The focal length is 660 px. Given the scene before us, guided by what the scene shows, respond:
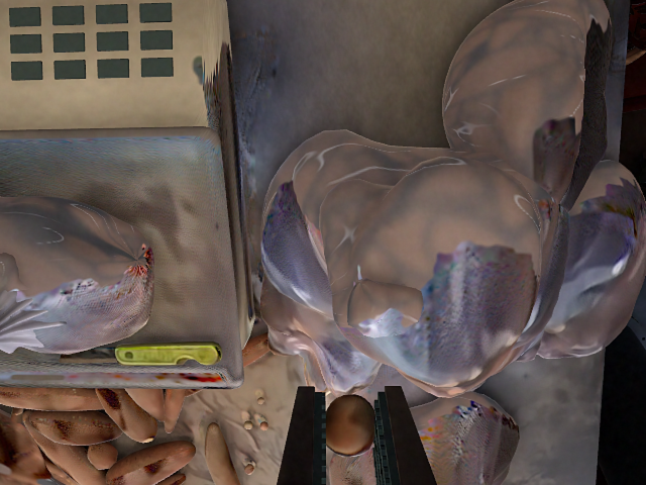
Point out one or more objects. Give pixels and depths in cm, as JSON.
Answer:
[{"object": "sweet potato", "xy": [219, 458], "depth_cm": 73.9}]

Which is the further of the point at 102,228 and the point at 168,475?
the point at 168,475

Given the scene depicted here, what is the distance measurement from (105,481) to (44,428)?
0.324 ft

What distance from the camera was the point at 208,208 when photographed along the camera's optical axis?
1.746 feet

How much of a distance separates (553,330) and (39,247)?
1.458 ft

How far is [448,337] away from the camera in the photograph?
424 mm

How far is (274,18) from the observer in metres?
0.563

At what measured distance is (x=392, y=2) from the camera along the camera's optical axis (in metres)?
0.552

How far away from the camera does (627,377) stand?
1.058m

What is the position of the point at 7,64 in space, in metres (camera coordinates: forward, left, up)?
(0.536, 0.257, 0.145)

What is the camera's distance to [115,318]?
505mm

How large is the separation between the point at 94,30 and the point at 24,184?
0.136 meters

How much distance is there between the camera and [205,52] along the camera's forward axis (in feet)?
1.721

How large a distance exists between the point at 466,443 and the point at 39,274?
17.55 inches

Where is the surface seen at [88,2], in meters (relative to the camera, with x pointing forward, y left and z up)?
(0.529, 0.189, 0.193)

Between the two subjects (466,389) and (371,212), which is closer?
(371,212)

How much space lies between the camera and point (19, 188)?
0.535 m

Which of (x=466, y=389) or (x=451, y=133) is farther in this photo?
(x=451, y=133)
